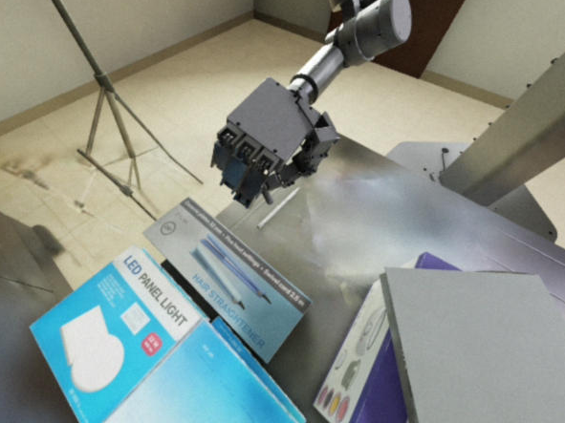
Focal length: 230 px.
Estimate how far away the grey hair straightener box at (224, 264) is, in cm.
39.0
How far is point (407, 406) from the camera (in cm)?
19.5
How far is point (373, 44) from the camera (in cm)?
33.5
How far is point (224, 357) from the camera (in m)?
0.295
